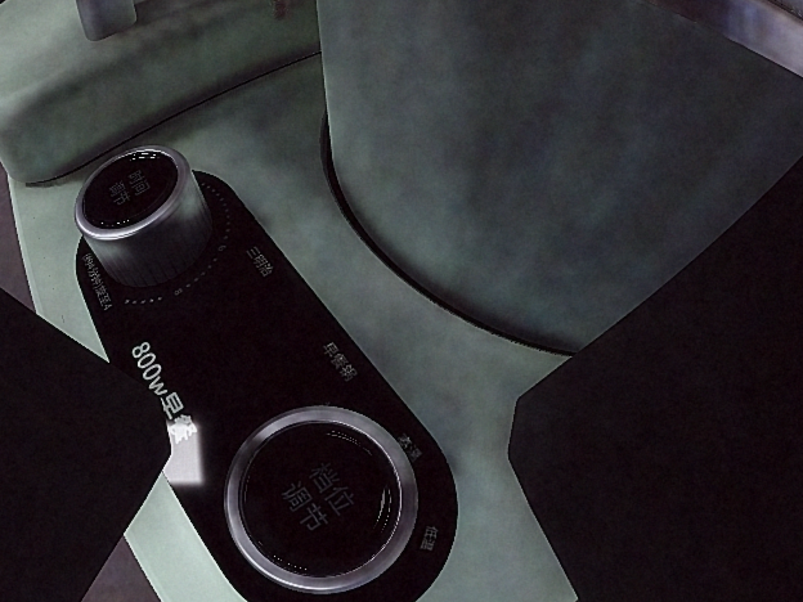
How far left/right must the TCP travel to sit in line with the spot at pixel 278,360? Reply in plain English.
I'd say 14 mm left.
Estimate the sideways and vertical offset of the spot at pixel 547,223 from the gripper's line of sight. Reply in plain English.
Go 36 mm right and 32 mm up.
how far ahead of the gripper tips is the spot at pixel 278,360 along its axis
Reply in plain English.
Estimated 31 mm.
Robot, how far forward along the gripper's axis is the spot at pixel 547,223 from your fingertips? Reply in plain English.
Something like 11 mm.
